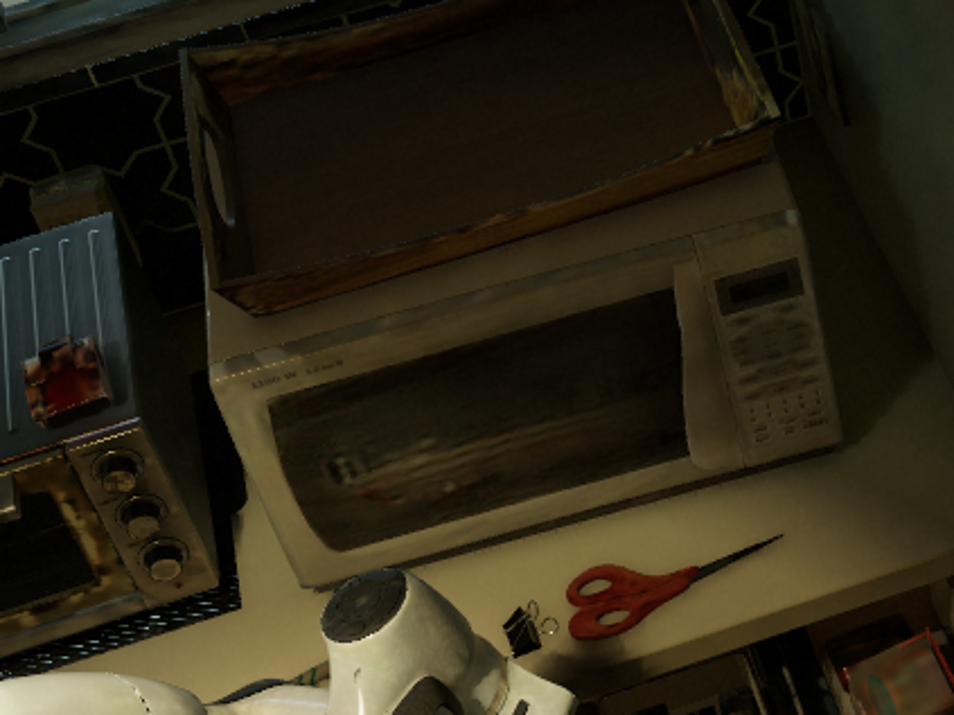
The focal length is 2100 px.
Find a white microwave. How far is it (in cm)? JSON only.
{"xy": [400, 461], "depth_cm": 184.7}
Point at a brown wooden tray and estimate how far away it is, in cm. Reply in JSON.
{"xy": [429, 149], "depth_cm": 193.1}
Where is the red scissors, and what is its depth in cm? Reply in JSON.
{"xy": [630, 598], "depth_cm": 188.3}
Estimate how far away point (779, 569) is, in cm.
189.3
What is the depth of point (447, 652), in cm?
152.7
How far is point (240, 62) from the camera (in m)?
2.018
